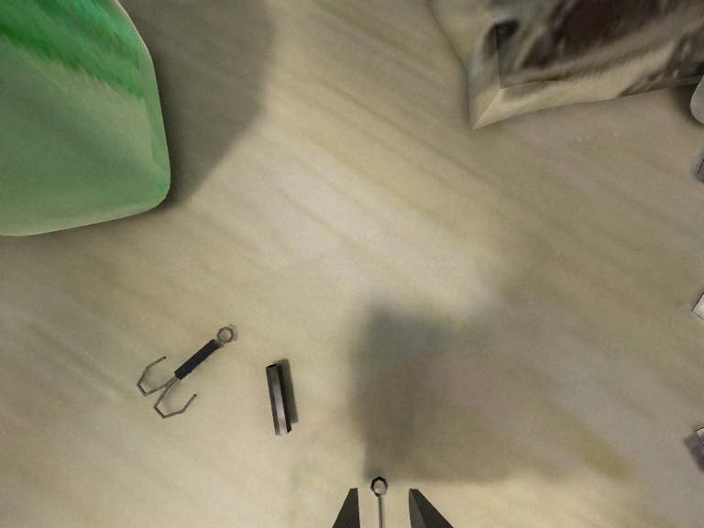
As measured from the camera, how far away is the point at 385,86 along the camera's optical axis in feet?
0.286

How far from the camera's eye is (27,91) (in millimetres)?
44

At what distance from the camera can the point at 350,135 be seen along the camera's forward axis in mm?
86

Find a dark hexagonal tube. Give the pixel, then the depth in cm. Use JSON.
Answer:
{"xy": [278, 399], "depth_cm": 7.2}

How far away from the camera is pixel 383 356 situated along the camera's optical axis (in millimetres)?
79

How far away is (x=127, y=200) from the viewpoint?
0.226ft

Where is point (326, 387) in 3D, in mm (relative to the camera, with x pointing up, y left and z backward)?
(-33, 7, -78)

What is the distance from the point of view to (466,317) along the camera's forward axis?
80 mm

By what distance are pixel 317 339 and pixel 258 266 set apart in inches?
1.03

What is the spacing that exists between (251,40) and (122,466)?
0.410 ft

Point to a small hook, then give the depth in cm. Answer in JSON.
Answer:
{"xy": [203, 351], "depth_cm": 7.5}

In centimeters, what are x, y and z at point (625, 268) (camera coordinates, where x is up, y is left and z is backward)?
(-0.1, -7.7, -8.2)

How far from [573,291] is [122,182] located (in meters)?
0.117

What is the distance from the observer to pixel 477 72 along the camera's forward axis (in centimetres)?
8.2

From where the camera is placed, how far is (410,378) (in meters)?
0.078

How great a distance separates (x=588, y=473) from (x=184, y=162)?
139 mm
